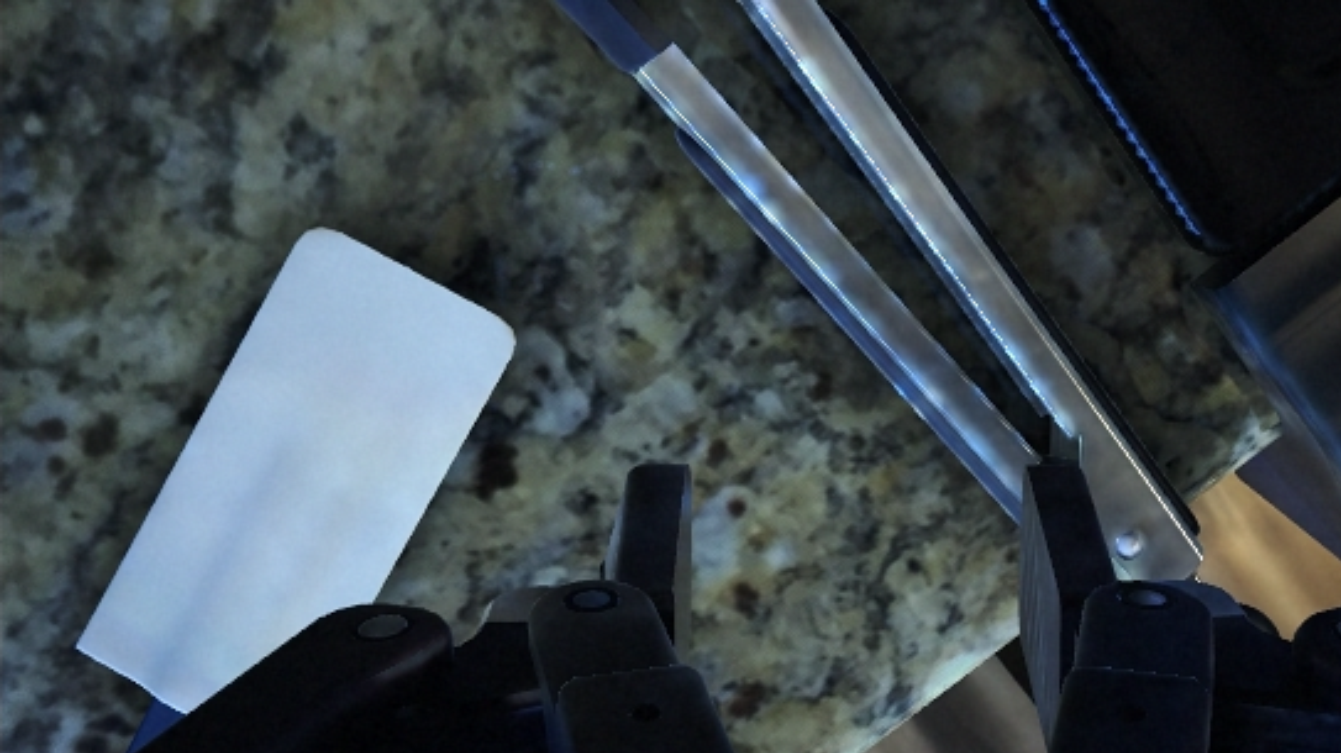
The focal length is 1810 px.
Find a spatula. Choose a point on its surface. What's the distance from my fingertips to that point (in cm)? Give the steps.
Where the fingertips would meet: at (850, 544), depth ≈ 21.7 cm
Spatula: at (371, 423), depth ≈ 32.2 cm
Forward = object depth − fingertip depth = 32.2 − 21.7 = 10.5 cm
Right of the fingertips ≈ -8.2 cm
Down from the fingertips ≈ -1.6 cm
Distance = √(forward² + right² + down²) = √(10.5² + (-8.2)² + (-1.6)²) = 13.4 cm
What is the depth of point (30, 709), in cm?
33.2
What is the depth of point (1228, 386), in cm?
35.4
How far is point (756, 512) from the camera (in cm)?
34.5
